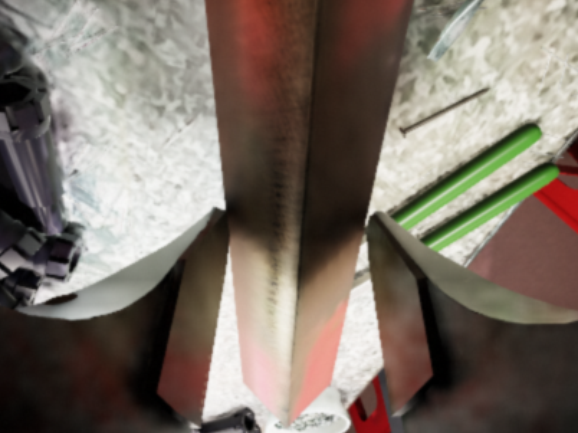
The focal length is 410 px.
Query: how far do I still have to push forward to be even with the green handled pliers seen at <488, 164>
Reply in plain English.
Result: 5 cm or so.
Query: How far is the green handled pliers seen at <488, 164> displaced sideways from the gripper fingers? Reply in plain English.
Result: Estimate: 9 cm to the right.
